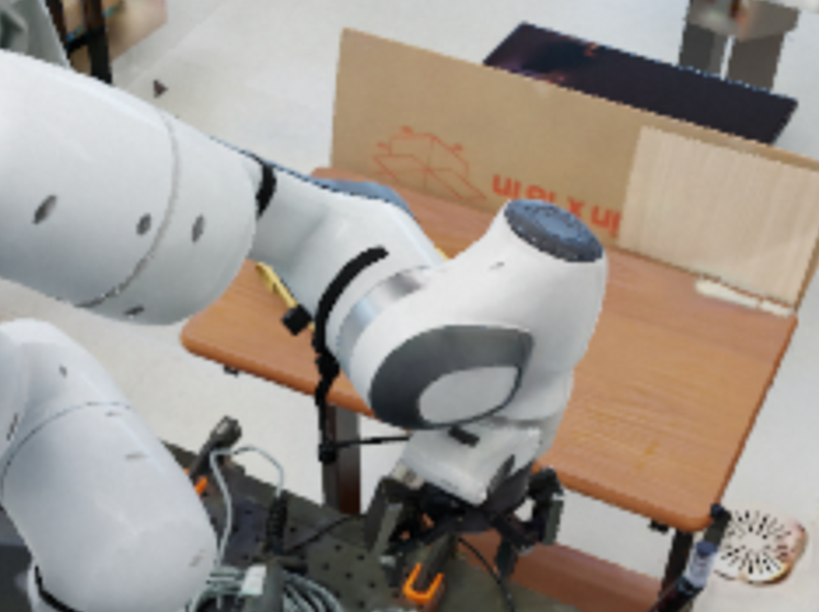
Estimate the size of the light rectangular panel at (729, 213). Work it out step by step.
Actual size ≈ 21.3 cm
Edges: (630, 180), (815, 242)
Apparent size = √((815 - 630)² + (242 - 180)²) = 195 px
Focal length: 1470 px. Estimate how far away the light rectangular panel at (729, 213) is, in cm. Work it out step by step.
Depth = focal length × actual size / apparent size = 1470 × 21.3 / 195 = 160.6 cm
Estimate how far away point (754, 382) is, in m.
1.545
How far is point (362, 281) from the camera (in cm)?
92.4
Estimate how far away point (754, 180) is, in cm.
158.0
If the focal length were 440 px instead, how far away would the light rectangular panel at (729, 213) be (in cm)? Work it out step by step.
Depth = focal length × actual size / apparent size = 440 × 21.3 / 195 = 48.1 cm
